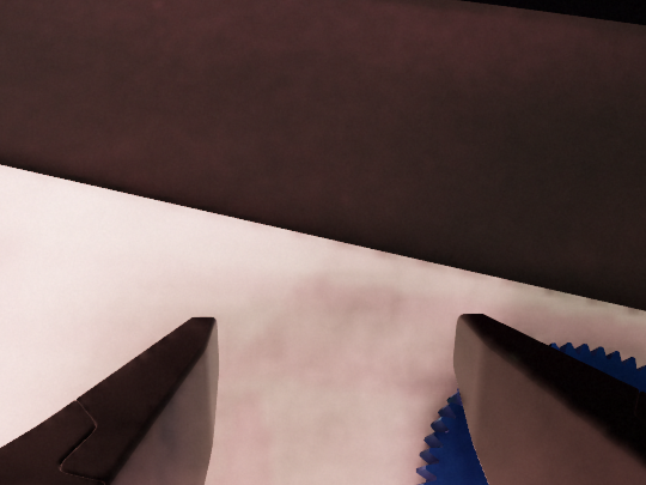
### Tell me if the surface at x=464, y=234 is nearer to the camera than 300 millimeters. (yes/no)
yes

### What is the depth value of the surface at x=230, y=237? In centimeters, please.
around 15.0 centimeters

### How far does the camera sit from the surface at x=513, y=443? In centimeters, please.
around 8.8 centimeters

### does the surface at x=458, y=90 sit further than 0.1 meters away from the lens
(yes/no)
yes

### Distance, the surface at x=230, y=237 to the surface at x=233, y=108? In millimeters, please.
around 40 millimeters

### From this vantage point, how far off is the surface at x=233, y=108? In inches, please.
around 6.7 inches

